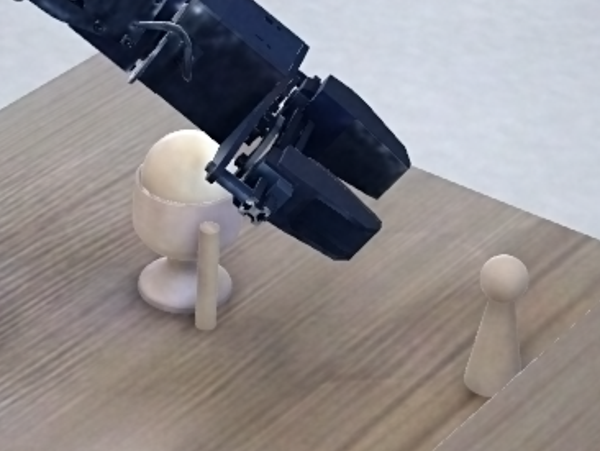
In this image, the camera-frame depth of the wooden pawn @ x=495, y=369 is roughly 1071 millimetres.
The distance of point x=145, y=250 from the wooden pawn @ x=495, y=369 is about 182 millimetres.
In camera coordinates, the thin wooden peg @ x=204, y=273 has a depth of 1091 millimetres.
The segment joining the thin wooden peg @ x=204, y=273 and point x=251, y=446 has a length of 89 millimetres.
